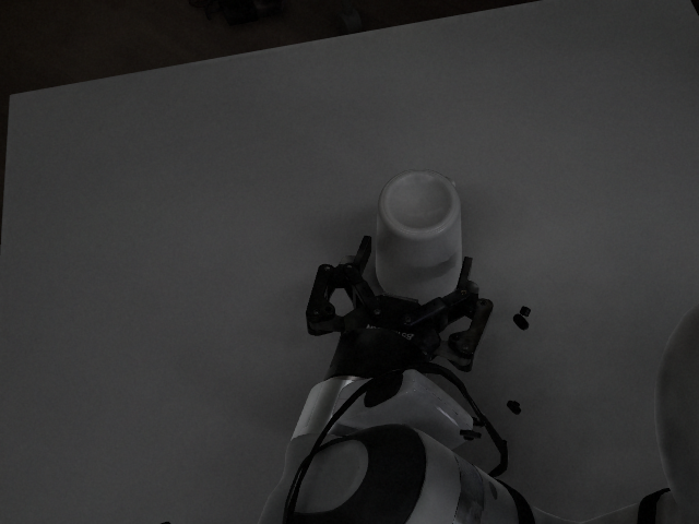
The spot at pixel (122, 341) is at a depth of 73 cm.
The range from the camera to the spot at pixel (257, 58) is 87 cm.
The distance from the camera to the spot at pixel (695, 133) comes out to 78 cm.
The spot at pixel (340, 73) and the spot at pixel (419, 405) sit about 48 cm from each other.
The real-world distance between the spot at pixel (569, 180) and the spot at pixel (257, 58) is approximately 38 cm.
